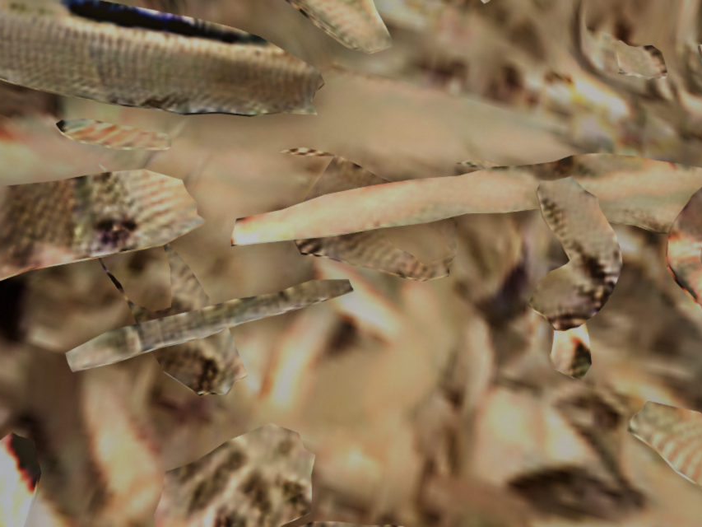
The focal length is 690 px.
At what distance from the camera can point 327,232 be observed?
15.3 centimetres

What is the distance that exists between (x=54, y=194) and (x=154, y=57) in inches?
1.53

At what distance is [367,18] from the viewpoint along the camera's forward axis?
0.165 m

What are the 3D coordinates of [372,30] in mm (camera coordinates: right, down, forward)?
(5, -56, 165)

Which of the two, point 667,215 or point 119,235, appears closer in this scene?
point 119,235

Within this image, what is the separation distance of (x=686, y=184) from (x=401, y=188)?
74 mm

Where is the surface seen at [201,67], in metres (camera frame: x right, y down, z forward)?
(-0.034, -0.044, 0.158)

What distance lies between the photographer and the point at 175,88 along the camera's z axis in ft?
0.511

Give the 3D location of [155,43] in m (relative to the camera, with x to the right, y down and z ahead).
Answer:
(-0.044, -0.050, 0.157)

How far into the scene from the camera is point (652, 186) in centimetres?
16.7

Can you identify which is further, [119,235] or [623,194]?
[623,194]

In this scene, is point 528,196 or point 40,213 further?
point 528,196

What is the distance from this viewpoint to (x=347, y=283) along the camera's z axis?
151 mm

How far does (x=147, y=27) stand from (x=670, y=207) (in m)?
0.131

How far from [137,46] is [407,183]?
69 mm

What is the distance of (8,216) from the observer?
0.140m

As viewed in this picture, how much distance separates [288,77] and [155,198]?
0.135 feet

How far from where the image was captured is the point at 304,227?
0.154 metres

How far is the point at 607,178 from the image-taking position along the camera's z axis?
166mm

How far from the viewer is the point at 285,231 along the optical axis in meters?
0.153

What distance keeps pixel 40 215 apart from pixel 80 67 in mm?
37
